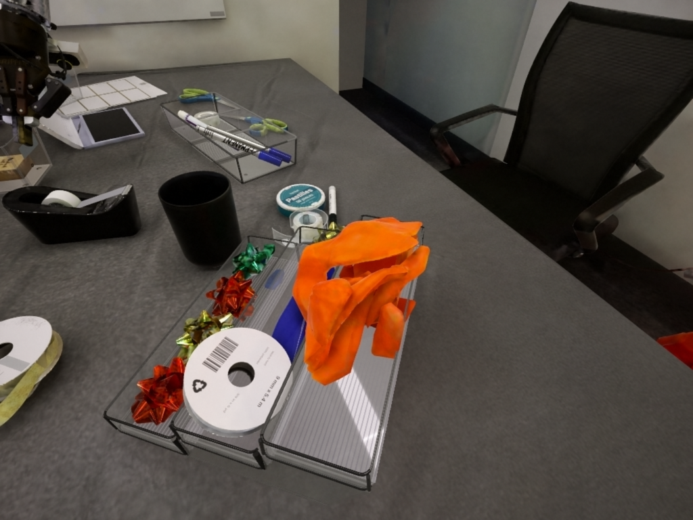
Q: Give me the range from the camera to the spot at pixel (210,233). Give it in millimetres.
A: approx. 425 mm
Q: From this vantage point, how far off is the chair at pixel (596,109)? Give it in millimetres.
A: approx. 1019 mm
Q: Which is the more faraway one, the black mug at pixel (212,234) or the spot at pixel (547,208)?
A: the spot at pixel (547,208)
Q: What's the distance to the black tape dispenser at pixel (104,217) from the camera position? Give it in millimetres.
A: approx. 484 mm
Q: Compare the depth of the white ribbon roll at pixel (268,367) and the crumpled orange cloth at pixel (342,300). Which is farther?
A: the white ribbon roll
